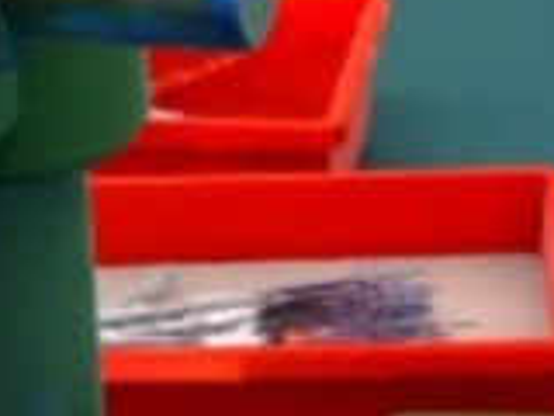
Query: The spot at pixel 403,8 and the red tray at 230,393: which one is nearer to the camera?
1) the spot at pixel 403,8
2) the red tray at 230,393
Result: 2) the red tray at 230,393
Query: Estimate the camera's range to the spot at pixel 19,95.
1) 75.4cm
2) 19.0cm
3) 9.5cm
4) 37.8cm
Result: 1) 75.4cm
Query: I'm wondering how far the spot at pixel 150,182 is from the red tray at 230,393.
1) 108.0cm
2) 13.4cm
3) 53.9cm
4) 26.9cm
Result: 2) 13.4cm
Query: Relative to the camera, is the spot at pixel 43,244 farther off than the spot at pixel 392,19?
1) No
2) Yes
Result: 1) No
